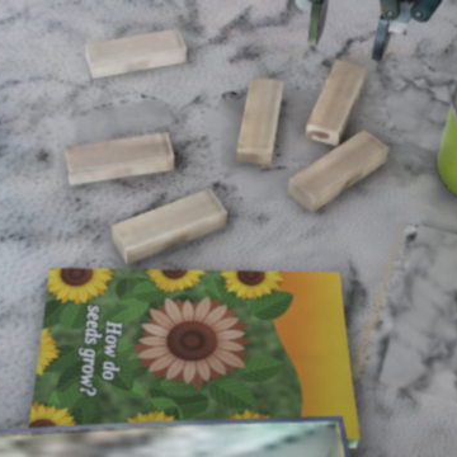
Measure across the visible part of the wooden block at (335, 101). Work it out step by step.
Real size ~ 2.6 cm
Edge pixels: (320, 95), (352, 109)
Size in pixels = sqrt((352 - 320)**2 + (109 - 95)**2) = 35 px
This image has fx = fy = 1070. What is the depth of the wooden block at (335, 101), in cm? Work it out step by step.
Distance = focal length * real size / size in pixels = 1070 * 2.6 / 35 = 79.5 cm
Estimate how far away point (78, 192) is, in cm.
75.6
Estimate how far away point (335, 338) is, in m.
0.663
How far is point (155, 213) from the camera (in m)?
0.722
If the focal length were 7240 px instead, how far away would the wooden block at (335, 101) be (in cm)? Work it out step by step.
Distance = focal length * real size / size in pixels = 7240 * 2.6 / 35 = 537.8 cm
